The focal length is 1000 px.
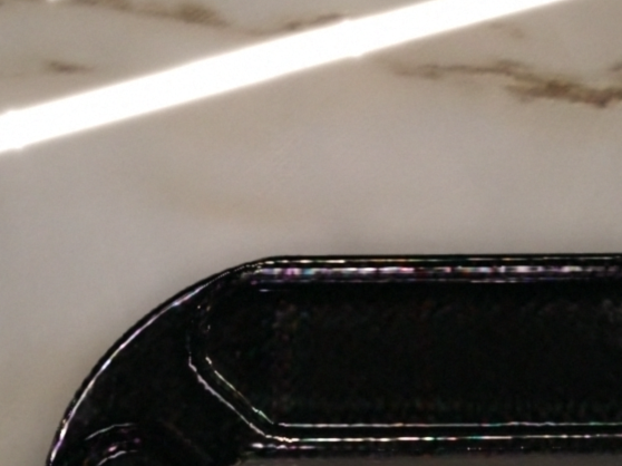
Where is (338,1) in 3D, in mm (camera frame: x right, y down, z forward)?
(7, -62, 265)

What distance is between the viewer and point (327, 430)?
0.657 ft

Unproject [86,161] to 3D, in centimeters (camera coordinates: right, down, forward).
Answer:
(-5.5, -1.8, 24.7)

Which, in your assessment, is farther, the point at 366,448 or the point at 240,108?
the point at 240,108

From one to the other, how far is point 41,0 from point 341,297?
12.1cm

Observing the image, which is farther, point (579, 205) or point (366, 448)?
point (579, 205)

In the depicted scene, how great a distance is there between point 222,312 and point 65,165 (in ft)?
0.206

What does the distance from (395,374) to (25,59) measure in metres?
0.129

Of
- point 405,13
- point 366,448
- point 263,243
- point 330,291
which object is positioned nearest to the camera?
point 366,448

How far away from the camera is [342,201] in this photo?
0.241 metres

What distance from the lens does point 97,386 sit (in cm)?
20.1

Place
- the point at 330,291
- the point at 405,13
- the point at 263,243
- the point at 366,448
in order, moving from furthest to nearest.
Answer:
the point at 405,13
the point at 263,243
the point at 330,291
the point at 366,448

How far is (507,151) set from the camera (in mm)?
246

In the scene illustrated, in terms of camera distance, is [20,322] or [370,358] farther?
[20,322]

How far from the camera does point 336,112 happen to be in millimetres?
251

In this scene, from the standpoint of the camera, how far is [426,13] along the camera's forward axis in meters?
0.263

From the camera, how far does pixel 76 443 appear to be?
0.642 ft

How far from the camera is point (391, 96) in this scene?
9.96 inches

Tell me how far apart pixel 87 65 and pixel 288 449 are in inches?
4.68

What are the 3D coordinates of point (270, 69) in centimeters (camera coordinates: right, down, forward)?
(-1.1, -4.2, 25.7)

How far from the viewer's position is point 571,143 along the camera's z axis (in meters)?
0.246

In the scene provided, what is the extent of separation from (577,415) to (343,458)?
48 millimetres

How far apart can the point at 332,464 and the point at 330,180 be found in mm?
74
